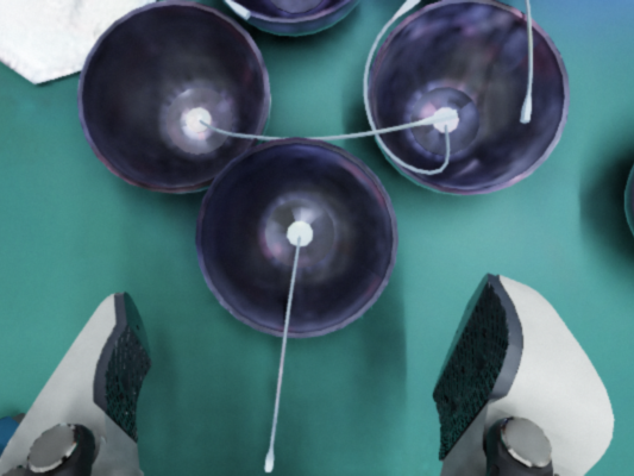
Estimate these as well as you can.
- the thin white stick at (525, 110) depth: 12.5 cm
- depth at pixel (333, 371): 16.2 cm
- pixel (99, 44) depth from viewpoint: 13.9 cm
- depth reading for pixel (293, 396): 16.3 cm
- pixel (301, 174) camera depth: 14.9 cm
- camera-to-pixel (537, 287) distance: 15.9 cm
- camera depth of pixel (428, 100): 15.9 cm
